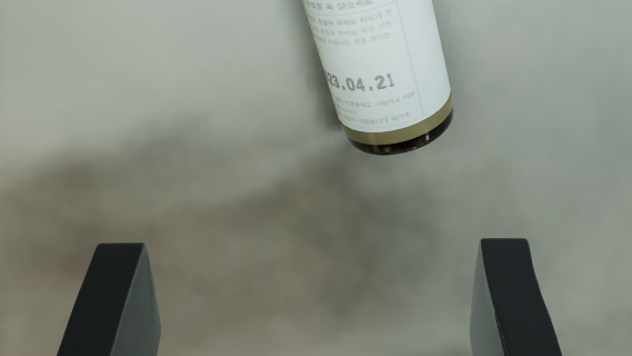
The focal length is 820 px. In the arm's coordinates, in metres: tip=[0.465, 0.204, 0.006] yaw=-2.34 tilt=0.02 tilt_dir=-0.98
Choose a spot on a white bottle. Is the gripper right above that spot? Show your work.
White bottle: at (392, 108)
Going straight down, the gripper lands at: (326, 102)
Offset right in the image ≈ 0.013 m
Offset up in the image ≈ 0.013 m
Image right, in the arm's axes = (cos(yaw), sin(yaw)) = (cos(-2.34), sin(-2.34)) = (-0.696, -0.718)
Image up, in the arm's axes = (-sin(yaw), cos(yaw)) = (0.718, -0.696)
Move = offset right * image right + offset up * image up = 0.013 * (-0.696, -0.718) + 0.013 * (0.718, -0.696) = (0.000, -0.018) m
Target = tip + move = (0.465, 0.204) + (0.000, -0.018) = (0.465, 0.186) m
Length of the move = sqrt(0.000^2 + (-0.018)^2) = 0.018 m
Lined up (within 0.02 m)? 0.018 < 0.02, so yes
